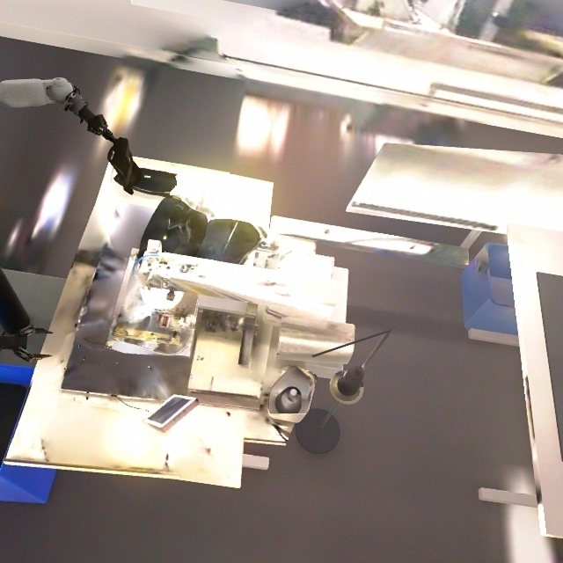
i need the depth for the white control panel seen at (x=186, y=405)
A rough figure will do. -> approx. 1.9 m
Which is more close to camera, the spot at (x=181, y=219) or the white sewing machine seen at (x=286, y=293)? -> the white sewing machine seen at (x=286, y=293)
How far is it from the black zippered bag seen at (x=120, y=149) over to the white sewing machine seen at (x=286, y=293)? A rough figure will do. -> approx. 1.0 m
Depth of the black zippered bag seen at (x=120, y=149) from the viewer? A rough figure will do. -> approx. 2.4 m
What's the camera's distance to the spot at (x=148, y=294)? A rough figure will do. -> approx. 2.4 m
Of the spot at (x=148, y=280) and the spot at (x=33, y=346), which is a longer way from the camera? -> the spot at (x=33, y=346)
